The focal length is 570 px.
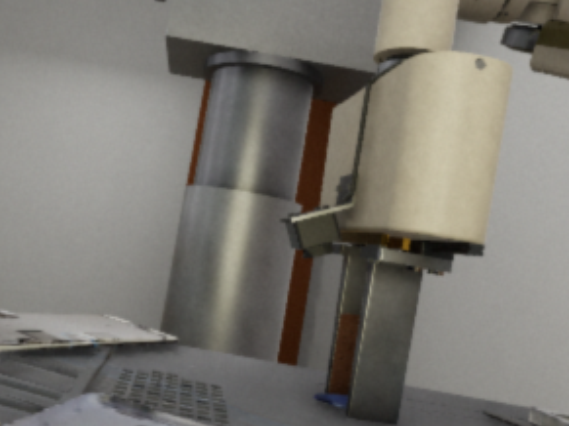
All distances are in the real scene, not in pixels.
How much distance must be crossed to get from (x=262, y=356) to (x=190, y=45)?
393 millimetres

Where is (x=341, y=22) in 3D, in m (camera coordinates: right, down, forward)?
(0.065, -0.236, 0.707)

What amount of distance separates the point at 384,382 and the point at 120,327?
0.597 feet

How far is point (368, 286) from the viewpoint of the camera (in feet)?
1.012

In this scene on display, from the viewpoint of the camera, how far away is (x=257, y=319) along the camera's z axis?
27.08 inches

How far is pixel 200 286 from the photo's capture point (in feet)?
2.228

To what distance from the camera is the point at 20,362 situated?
0.277 metres

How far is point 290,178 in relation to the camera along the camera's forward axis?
72.6cm

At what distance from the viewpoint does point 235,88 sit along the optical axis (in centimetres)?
70.5

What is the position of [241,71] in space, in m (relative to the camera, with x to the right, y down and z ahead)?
(-0.058, -0.179, 0.705)

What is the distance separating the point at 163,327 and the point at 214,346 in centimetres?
8.2

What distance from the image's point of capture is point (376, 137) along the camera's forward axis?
0.306 metres

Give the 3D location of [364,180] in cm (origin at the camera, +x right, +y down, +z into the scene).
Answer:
(4.0, -1.8, 31.3)

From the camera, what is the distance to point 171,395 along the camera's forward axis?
279mm

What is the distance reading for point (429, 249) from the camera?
0.966ft
